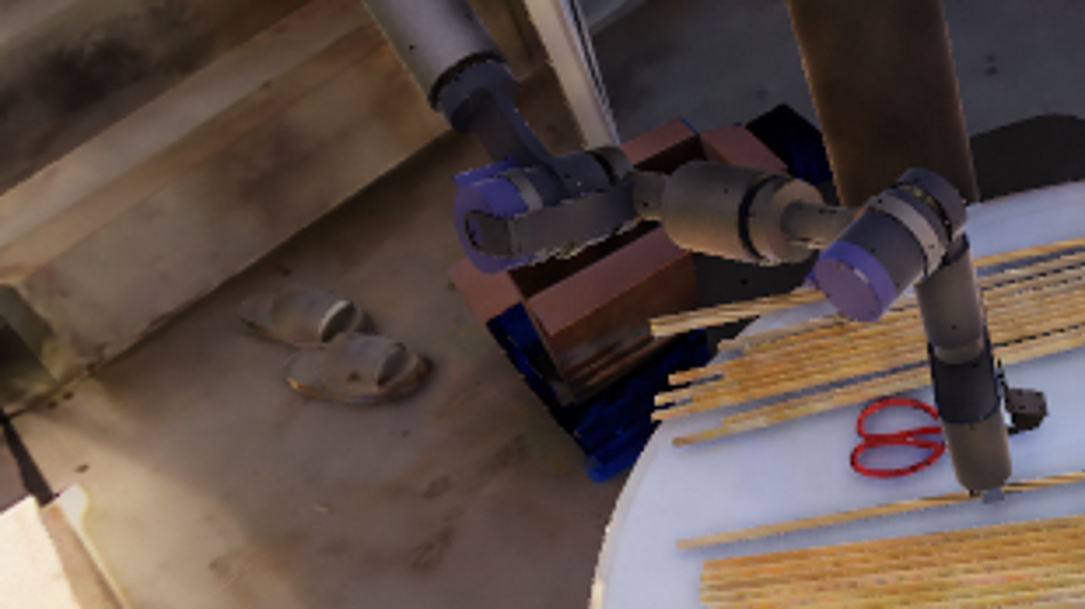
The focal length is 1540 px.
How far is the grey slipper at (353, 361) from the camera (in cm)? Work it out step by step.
True size ≈ 12.3 cm
Edge pixels: (353, 333), (353, 402)
Size in the image = 402 - 333 = 69 px
Distance = focal length · true size / size in the image = 1540 · 12.3 / 69 = 274.5 cm
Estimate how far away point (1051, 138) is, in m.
2.078
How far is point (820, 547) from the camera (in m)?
1.314
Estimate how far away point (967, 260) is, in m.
1.106
